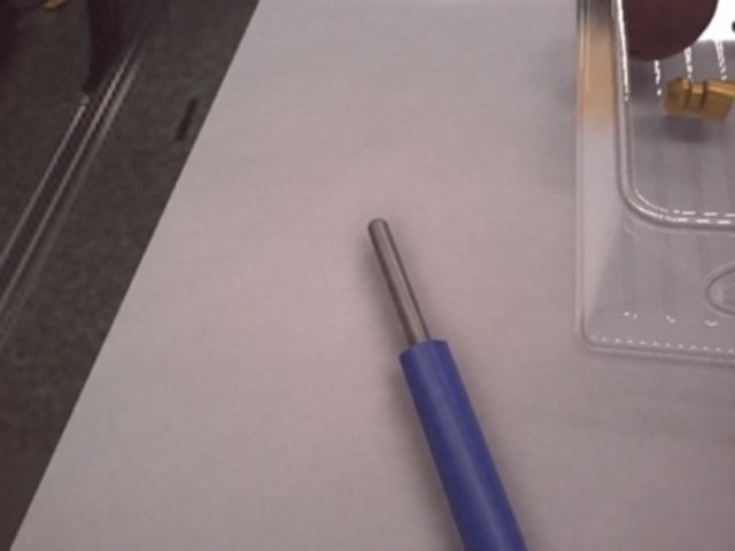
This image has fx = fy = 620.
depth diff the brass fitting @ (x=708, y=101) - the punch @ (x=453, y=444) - 0.038m.
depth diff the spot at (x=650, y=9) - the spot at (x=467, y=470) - 0.039m.
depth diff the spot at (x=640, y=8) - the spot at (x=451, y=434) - 0.035m.
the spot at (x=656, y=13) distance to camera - 0.187m.
